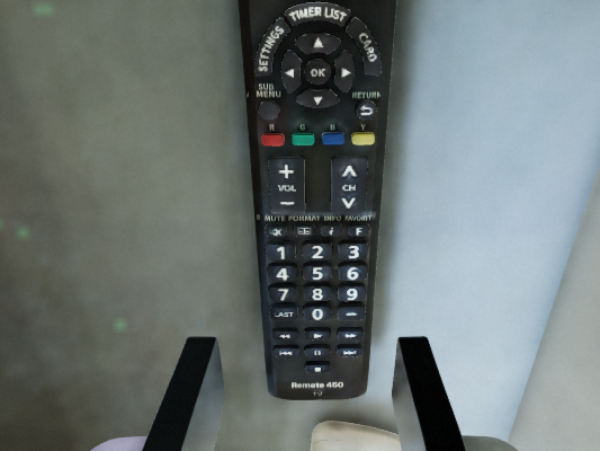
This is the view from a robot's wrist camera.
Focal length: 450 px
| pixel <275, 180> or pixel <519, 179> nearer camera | Pixel <275, 180> |
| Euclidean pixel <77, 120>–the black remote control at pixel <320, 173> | 101 millimeters |
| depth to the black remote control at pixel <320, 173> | 166 millimeters |
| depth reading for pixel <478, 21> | 162 millimeters |
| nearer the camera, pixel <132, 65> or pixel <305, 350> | Pixel <132, 65> |
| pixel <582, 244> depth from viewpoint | 198 millimeters |
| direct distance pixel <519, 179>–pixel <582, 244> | 44 millimeters |
